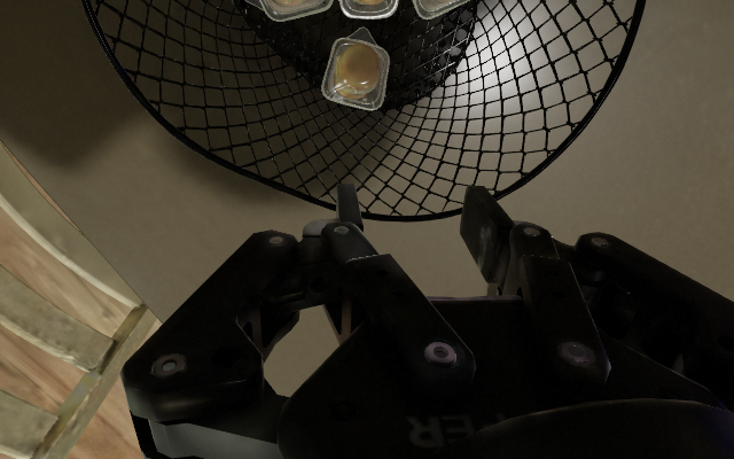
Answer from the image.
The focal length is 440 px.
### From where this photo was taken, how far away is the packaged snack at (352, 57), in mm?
236 millimeters

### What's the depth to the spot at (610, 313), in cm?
13.4 centimeters

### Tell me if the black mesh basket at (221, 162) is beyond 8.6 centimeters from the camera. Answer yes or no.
yes

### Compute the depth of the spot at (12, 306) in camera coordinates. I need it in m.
0.459 meters

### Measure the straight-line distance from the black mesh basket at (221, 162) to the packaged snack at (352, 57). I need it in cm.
9.9 centimeters

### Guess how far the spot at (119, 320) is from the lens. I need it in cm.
151.2 centimeters

